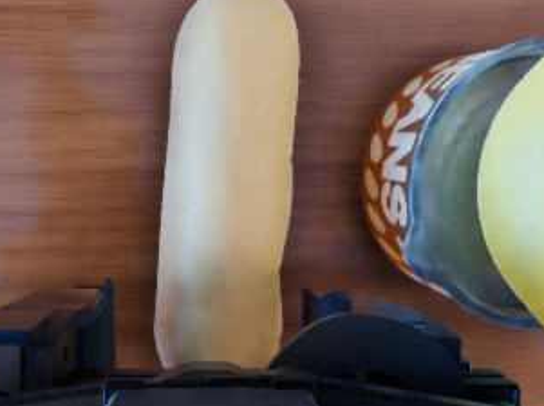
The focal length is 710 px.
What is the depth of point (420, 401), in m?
0.093
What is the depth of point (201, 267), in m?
0.151
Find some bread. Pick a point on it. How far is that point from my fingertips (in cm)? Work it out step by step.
Where the fingertips would meet: at (213, 338), depth ≈ 15.8 cm
Bread: at (217, 235), depth ≈ 14.9 cm
Forward = object depth - fingertip depth = 14.9 - 15.8 = -0.9 cm
Right of the fingertips ≈ 0.1 cm
Down from the fingertips ≈ -2.3 cm
Straight-line distance = sqrt(forward^2 + right^2 + down^2) = sqrt((-0.9)^2 + 0.1^2 + (-2.3)^2) = 2.5 cm
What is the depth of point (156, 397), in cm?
8.9
